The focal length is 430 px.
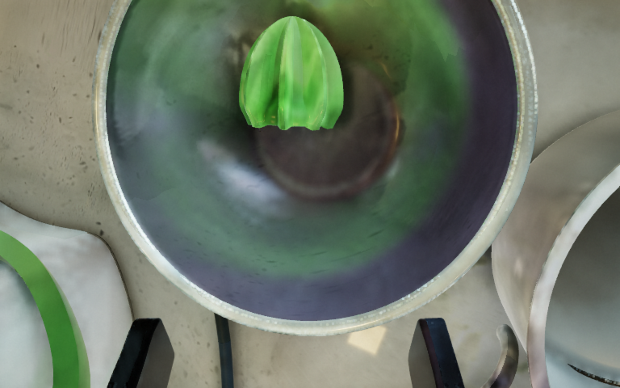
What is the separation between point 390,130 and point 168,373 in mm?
181

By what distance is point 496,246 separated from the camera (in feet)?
0.769

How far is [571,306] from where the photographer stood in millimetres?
244

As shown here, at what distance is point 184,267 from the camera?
21.7 centimetres

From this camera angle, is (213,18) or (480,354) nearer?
(213,18)

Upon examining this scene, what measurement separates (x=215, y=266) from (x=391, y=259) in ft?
0.307

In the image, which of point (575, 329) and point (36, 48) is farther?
point (36, 48)

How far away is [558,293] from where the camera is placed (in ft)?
0.801

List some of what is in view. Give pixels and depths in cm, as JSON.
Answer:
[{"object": "green lemon reamer", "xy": [274, 83], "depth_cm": 22.2}, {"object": "power cord", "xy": [222, 330], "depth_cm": 28.4}]

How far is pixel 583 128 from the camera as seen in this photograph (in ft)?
0.713

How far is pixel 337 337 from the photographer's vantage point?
0.283 meters

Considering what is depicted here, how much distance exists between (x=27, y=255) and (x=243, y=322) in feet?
0.401

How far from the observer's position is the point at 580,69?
231mm

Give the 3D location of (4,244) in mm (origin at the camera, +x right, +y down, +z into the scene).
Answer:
(-163, 27, 231)

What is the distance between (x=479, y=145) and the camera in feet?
0.673

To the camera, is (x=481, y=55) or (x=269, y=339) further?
(x=269, y=339)

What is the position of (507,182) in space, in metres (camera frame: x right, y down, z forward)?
(0.080, -0.005, 0.174)

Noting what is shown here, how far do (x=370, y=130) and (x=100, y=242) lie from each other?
0.659ft
